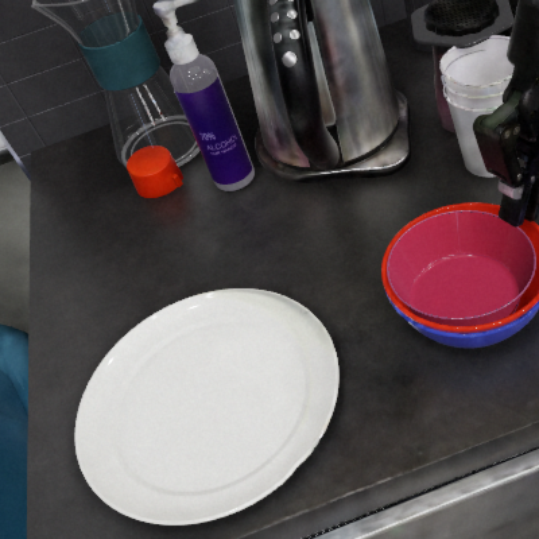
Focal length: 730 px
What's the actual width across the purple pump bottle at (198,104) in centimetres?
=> Approximately 4.5 cm.
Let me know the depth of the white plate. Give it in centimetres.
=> Close to 62.5 cm.
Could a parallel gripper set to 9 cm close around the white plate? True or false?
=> false
